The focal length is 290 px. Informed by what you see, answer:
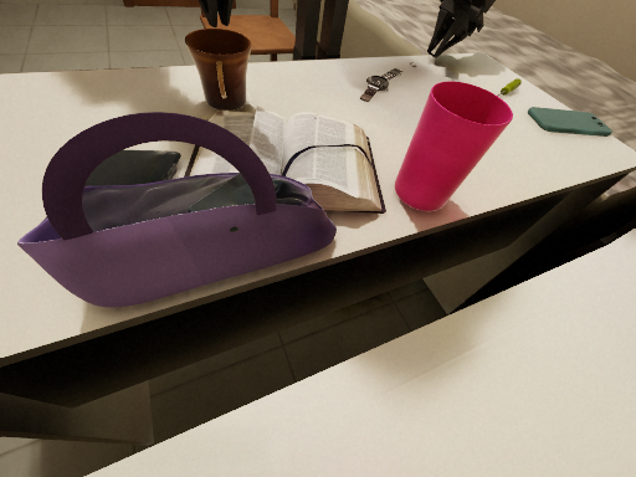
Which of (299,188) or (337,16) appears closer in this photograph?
(299,188)

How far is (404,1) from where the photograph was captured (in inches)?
54.24

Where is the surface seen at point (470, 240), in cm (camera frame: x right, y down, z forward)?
(33.0, 0.4, 62.7)

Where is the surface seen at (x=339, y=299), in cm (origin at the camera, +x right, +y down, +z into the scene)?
(4.4, 12.5, 58.8)

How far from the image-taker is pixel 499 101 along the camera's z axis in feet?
1.022

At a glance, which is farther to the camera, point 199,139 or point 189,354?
point 189,354

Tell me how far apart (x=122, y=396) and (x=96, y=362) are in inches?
14.98

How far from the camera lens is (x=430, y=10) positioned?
1.355 metres

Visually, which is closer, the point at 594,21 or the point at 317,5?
the point at 317,5

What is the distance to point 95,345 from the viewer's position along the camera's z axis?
351mm

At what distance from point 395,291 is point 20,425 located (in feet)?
3.442

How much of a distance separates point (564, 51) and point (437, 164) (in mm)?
1509

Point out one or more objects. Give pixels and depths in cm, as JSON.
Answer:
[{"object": "brown mug", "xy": [230, 60], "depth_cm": 39.5}, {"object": "purple bag", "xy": [142, 258], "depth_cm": 20.8}, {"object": "teal phone case", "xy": [598, 128], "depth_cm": 57.4}, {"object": "silver wristwatch", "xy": [372, 88], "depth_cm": 56.2}, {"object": "pink cup", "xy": [432, 162], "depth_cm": 32.0}]

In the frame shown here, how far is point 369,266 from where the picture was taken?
50.9 cm

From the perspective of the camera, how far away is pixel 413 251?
538 millimetres

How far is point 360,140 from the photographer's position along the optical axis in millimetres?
417

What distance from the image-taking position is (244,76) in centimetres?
43.7

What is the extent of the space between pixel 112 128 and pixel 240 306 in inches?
12.91
